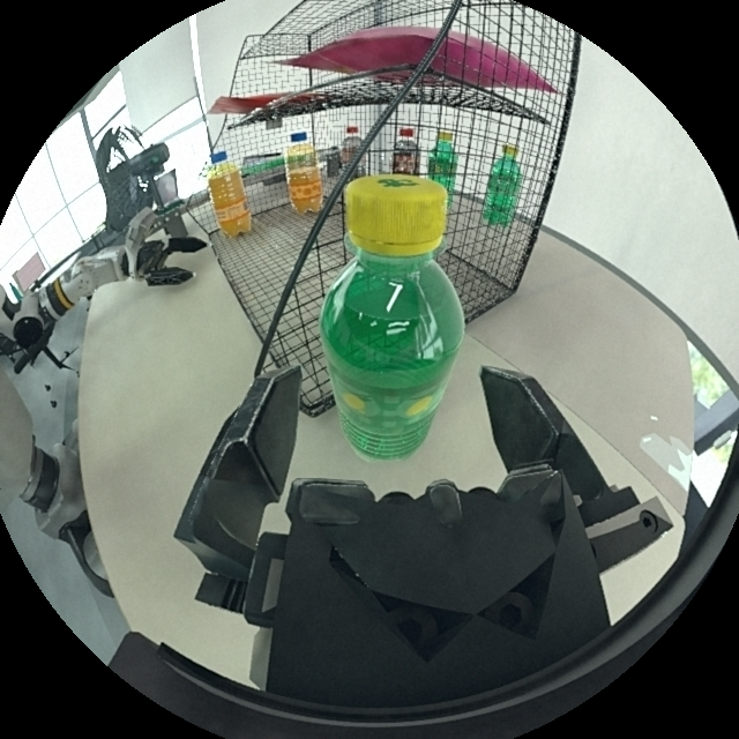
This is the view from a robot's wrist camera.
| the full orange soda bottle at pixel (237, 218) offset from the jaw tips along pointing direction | 37 cm. |
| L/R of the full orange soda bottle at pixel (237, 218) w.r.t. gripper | Left. |
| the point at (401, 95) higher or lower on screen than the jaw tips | Higher. |
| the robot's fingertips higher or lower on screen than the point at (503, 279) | Lower. |
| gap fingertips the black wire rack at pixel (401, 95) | 12 cm. |
